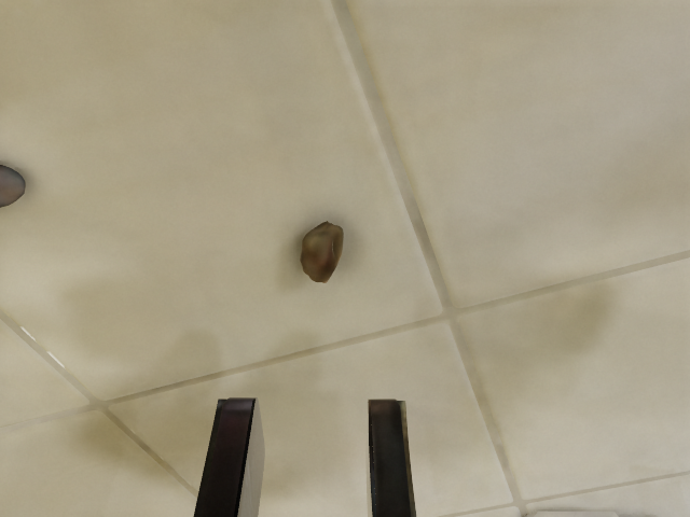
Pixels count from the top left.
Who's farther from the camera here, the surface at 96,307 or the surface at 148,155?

surface at 96,307

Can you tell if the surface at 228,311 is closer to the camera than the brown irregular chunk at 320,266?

No.

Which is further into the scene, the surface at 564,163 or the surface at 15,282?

surface at 15,282

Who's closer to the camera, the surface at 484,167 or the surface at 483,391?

surface at 484,167

